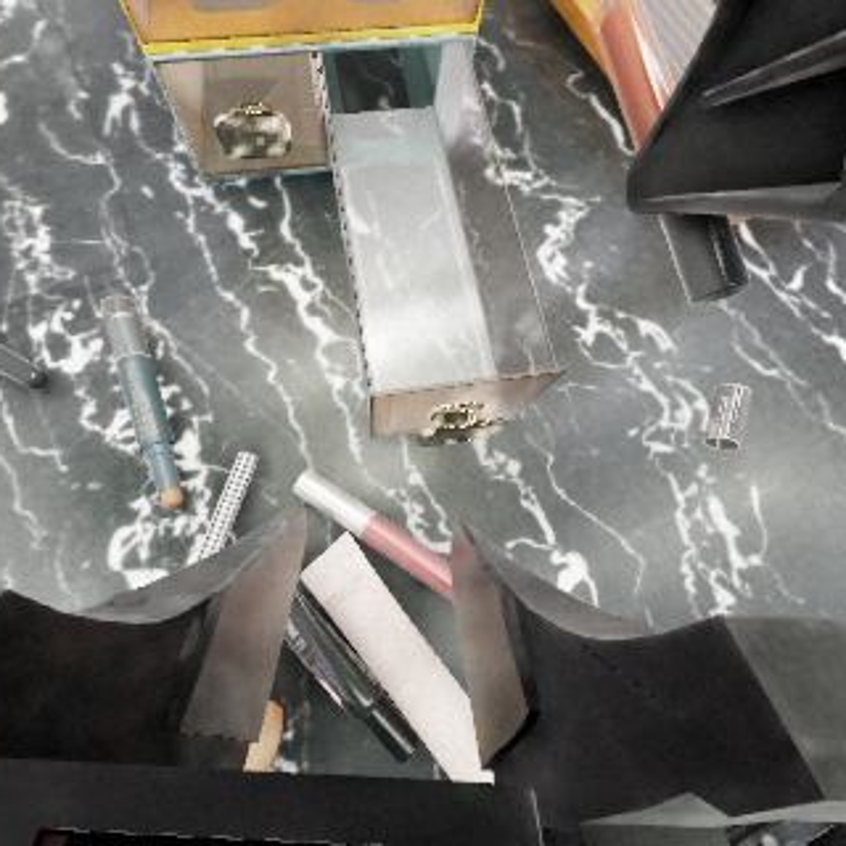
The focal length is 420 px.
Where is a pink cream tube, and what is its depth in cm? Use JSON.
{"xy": [429, 704], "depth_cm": 17.6}
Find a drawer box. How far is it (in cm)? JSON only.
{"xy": [403, 77], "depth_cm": 26.8}
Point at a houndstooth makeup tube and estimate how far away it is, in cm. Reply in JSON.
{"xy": [241, 474], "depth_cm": 21.2}
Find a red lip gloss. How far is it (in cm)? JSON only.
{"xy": [400, 548], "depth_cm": 20.0}
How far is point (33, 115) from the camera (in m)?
0.282
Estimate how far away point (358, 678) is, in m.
0.183
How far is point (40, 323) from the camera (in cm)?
24.1
